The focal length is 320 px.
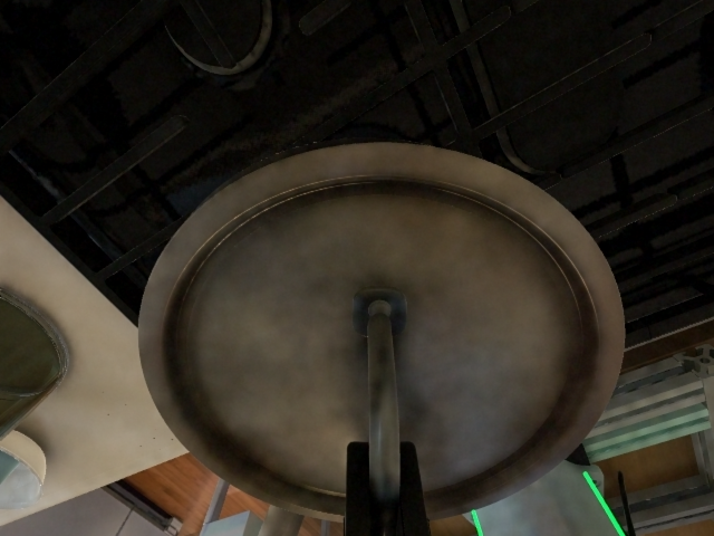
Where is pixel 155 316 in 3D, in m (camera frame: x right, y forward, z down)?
(-0.075, 0.117, 0.018)

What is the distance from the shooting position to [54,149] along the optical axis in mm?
252

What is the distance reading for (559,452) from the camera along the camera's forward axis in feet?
0.468

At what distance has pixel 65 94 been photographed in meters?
0.195

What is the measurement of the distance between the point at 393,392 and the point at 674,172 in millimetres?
330

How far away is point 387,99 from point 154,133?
166 millimetres

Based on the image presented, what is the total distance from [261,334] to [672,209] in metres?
0.358

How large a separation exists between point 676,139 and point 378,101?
0.826ft

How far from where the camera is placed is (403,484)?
8.8 centimetres

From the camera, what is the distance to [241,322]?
0.119 meters

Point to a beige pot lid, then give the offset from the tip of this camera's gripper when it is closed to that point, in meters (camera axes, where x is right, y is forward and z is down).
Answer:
[363,284], offset (-0.006, 0.004, -0.058)

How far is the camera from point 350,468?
0.092 metres

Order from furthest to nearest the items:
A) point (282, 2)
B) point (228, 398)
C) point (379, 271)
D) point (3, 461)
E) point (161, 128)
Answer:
point (3, 461) → point (282, 2) → point (161, 128) → point (228, 398) → point (379, 271)

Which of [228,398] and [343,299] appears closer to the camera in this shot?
[343,299]

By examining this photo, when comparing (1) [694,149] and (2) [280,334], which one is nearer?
(2) [280,334]

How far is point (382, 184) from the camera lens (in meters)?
0.102

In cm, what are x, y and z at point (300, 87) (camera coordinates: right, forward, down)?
(-4.4, 24.6, -14.0)

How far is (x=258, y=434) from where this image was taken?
144 millimetres
